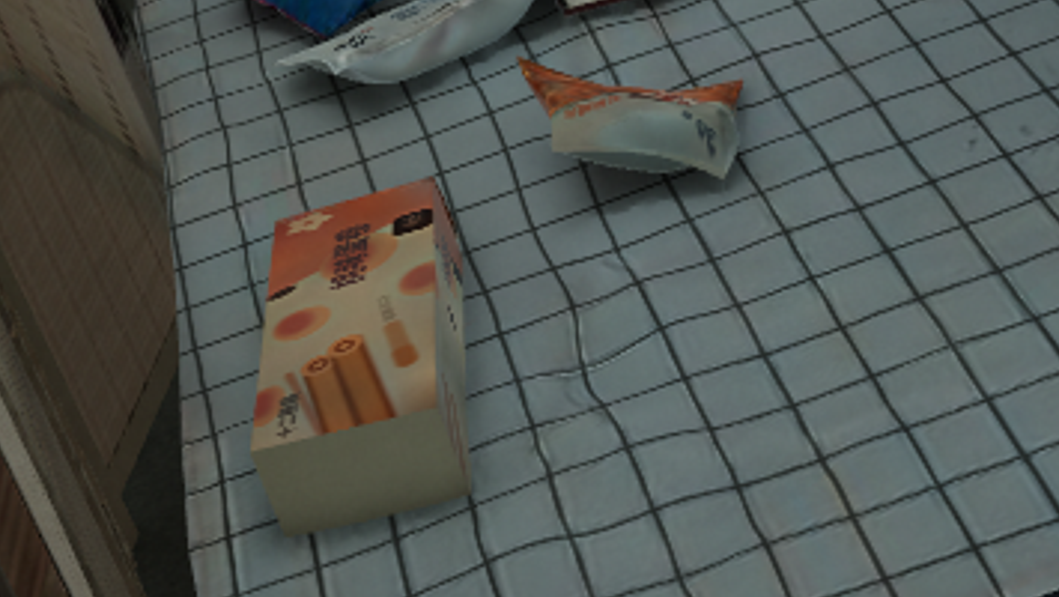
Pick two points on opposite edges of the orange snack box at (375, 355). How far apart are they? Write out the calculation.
True size ≈ 9.9 cm
Edges: (259, 361), (464, 352)
Size in the image = √((464 − 259)² + (361 − 352)²) = 205 px
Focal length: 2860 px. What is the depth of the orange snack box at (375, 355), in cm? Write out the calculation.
Distance = focal length × true size ÷ size in the image = 2860 × 9.9 ÷ 205 = 138.1 cm
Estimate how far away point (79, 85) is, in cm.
285.1
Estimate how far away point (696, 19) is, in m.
1.62
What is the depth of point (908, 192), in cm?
138.5
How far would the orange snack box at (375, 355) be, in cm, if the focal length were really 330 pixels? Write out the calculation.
Distance = focal length × true size ÷ size in the image = 330 × 9.9 ÷ 205 = 15.9 cm
